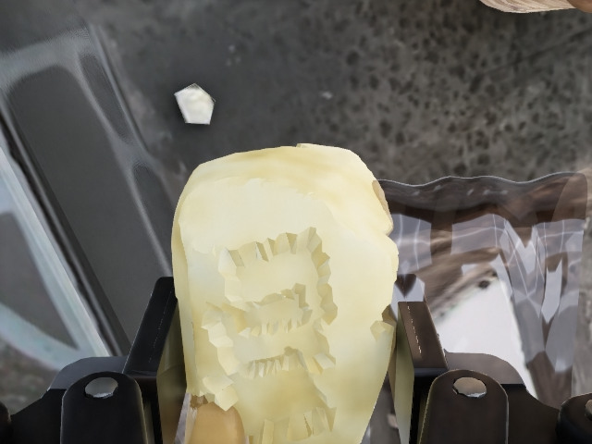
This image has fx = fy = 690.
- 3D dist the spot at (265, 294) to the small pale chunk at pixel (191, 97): 27.1 centimetres
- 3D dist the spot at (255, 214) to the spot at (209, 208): 0.9 centimetres
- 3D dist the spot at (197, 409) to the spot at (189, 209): 4.4 centimetres
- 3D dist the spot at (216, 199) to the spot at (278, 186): 1.2 centimetres
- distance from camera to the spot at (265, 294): 12.9 centimetres
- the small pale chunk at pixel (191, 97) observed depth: 38.2 centimetres
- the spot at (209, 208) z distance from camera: 12.6 centimetres
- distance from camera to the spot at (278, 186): 12.6 centimetres
